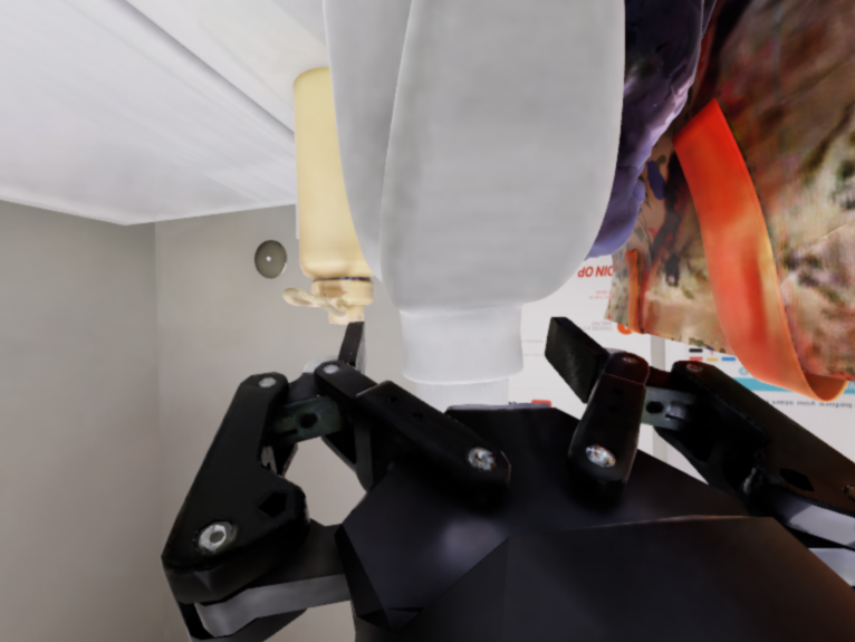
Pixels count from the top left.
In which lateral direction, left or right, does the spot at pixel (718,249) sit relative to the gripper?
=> right
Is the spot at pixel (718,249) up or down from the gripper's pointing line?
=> up
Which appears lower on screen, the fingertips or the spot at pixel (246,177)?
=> the fingertips
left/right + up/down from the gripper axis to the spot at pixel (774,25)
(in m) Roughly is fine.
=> right by 0.15 m / up by 0.13 m
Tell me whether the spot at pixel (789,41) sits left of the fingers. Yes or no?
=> no
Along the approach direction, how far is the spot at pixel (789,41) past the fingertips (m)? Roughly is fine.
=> 0.02 m
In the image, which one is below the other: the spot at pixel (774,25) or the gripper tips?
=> the gripper tips
